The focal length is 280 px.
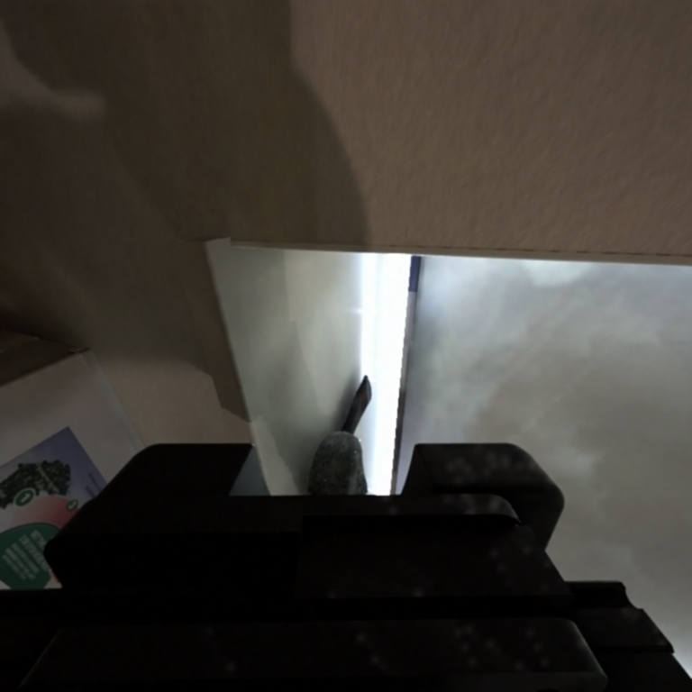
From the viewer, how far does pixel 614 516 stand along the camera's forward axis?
0.551 m

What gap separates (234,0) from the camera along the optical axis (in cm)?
9.1

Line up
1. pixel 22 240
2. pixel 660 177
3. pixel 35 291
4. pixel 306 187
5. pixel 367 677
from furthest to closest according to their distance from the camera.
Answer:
pixel 35 291 > pixel 22 240 > pixel 306 187 > pixel 660 177 > pixel 367 677

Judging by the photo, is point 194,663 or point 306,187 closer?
point 194,663

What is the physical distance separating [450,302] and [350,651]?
491 mm

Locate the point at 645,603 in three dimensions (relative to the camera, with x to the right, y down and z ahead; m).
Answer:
(0.678, 0.582, 0.626)

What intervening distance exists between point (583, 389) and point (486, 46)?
54.6cm

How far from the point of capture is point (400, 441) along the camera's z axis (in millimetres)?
649

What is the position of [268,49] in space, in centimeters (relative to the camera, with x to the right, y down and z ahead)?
(-2.6, -10.0, 9.4)

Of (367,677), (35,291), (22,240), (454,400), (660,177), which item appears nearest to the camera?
(367,677)

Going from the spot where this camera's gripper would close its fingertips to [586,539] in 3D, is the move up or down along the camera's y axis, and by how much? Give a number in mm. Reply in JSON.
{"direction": "down", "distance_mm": 341}

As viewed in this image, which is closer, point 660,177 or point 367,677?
point 367,677

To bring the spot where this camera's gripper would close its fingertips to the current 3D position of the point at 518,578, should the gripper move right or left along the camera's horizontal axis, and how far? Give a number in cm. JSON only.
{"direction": "right", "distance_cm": 2.3}

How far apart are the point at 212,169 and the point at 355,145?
6.6 centimetres

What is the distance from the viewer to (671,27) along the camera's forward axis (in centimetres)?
6.5

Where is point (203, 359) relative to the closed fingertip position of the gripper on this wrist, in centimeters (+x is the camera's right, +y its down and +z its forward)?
(-9.0, -6.9, 3.7)

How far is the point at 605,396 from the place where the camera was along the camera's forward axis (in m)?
0.453

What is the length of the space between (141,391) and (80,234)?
125mm

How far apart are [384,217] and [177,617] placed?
4.47 inches

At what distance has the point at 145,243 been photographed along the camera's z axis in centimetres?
15.4

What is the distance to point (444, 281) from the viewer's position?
0.459m

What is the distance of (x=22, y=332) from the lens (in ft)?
0.850

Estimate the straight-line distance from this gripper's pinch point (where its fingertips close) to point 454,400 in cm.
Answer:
46.4

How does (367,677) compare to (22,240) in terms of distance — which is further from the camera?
(22,240)

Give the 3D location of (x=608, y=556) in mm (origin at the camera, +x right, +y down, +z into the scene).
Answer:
(570, 456, 601)

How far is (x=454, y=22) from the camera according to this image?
7.6 cm

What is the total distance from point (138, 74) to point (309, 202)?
0.087 meters
